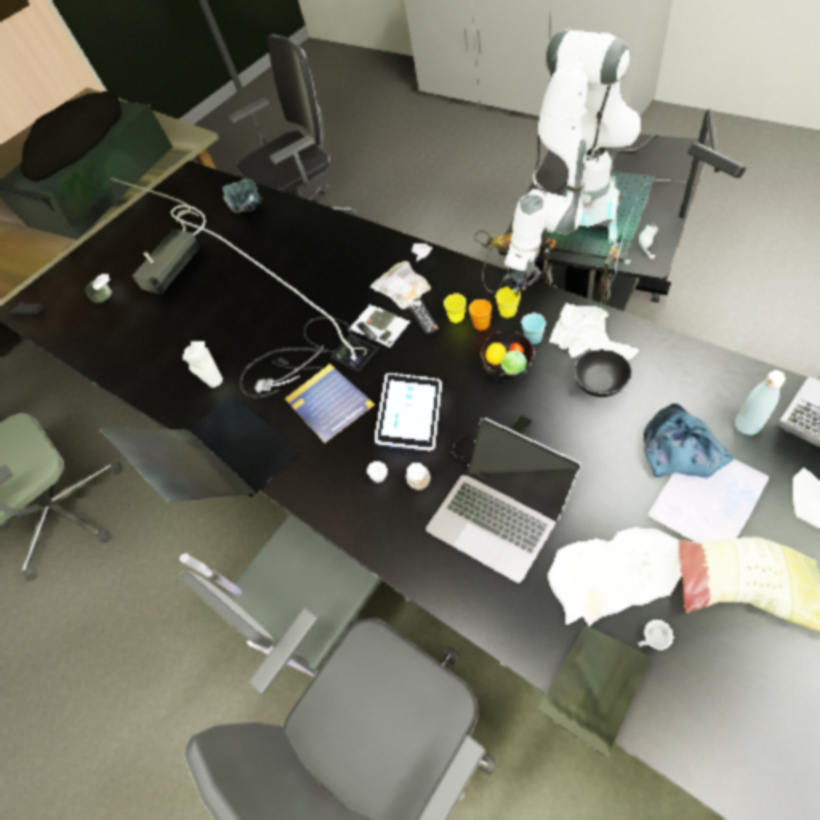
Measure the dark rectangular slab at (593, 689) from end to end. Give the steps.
Physical size ~ 24.9 cm
Opposite edges: (571, 735), (618, 640)
Apparent size = sqrt((618 - 571)**2 + (735 - 640)**2) = 106 px
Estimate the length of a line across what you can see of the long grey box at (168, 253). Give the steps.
Physical size ~ 31.7 cm
Opposite edges: (141, 287), (186, 232)
Apparent size = sqrt((186 - 141)**2 + (287 - 232)**2) = 71 px
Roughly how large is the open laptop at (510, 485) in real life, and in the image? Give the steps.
Physical size ~ 37.1 cm
Opposite edges: (474, 558), (534, 440)
Apparent size = sqrt((534 - 474)**2 + (558 - 440)**2) = 132 px
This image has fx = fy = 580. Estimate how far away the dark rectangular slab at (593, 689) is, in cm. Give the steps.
Depth = focal length * physical size / apparent size = 580 * 24.9 / 106 = 136.2 cm
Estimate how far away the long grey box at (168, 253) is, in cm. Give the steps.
Depth = focal length * physical size / apparent size = 580 * 31.7 / 71 = 259.0 cm
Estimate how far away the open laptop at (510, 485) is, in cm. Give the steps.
Depth = focal length * physical size / apparent size = 580 * 37.1 / 132 = 163.0 cm
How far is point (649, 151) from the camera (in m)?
2.293
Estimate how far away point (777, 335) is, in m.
2.682
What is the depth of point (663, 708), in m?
1.354
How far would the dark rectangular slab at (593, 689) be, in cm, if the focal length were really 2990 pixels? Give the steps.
Depth = focal length * physical size / apparent size = 2990 * 24.9 / 106 = 702.4 cm
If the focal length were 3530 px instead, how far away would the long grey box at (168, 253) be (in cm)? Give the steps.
Depth = focal length * physical size / apparent size = 3530 * 31.7 / 71 = 1576.1 cm
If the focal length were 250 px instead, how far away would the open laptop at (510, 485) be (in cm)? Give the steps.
Depth = focal length * physical size / apparent size = 250 * 37.1 / 132 = 70.3 cm
